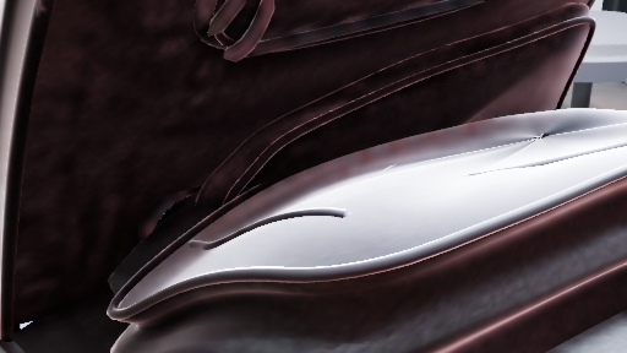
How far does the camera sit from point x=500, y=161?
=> 0.302 m
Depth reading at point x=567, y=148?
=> 0.311 m
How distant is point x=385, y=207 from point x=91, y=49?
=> 0.093 m
